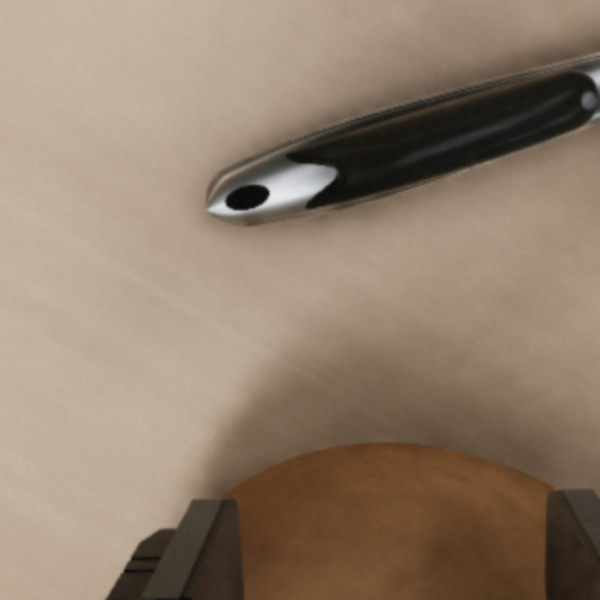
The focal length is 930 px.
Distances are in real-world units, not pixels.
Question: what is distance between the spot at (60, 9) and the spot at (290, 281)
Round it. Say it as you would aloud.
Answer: three inches

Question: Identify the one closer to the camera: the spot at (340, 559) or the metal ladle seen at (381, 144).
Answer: the spot at (340, 559)

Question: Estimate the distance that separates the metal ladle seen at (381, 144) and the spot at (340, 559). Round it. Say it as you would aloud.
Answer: four inches

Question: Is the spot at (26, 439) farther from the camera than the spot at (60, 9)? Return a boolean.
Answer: true

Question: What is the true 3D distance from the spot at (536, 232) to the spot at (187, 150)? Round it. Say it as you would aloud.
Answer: four inches

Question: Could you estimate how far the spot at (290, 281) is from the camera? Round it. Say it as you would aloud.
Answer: ten inches

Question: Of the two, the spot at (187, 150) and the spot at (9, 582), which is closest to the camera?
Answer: the spot at (187, 150)

